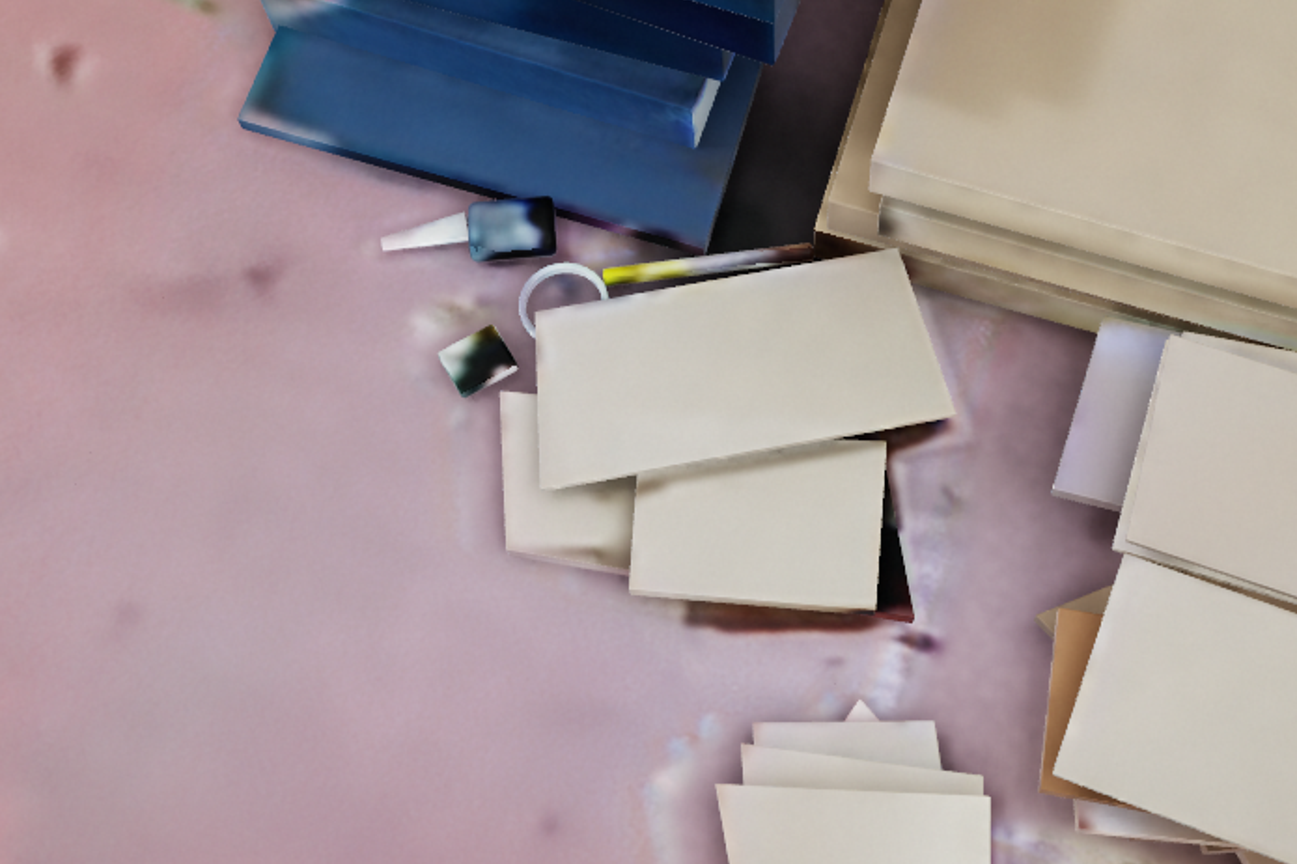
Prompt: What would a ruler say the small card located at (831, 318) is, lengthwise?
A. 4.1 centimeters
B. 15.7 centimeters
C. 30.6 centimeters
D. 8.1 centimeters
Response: B.

